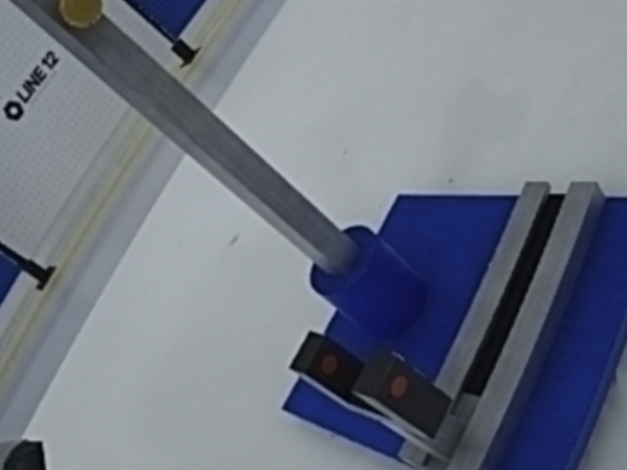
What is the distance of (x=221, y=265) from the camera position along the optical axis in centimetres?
45.9

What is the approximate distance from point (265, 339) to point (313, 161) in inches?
5.74

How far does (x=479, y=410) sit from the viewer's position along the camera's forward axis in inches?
8.64

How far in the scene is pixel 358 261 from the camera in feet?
0.876

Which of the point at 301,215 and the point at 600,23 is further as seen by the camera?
the point at 600,23

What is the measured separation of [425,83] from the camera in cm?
41.9

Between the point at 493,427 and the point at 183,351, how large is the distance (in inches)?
10.23

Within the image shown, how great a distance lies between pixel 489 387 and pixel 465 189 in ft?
0.443

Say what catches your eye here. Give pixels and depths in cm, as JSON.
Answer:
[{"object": "black u-shaped bracket", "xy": [396, 406], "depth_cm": 17.5}, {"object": "column", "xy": [121, 61], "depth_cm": 20.5}]

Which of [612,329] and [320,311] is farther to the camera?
[320,311]

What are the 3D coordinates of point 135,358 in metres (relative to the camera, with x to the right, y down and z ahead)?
(-0.133, 0.093, 0.464)

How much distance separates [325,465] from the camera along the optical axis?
28.2 centimetres

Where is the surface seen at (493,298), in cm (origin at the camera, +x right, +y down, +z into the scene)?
(7.1, 2.5, 24.6)

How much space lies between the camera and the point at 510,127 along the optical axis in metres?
0.335

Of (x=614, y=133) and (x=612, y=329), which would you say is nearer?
(x=612, y=329)

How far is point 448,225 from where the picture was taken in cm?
30.5

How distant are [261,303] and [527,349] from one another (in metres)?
0.206

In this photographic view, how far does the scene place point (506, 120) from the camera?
1.115 ft
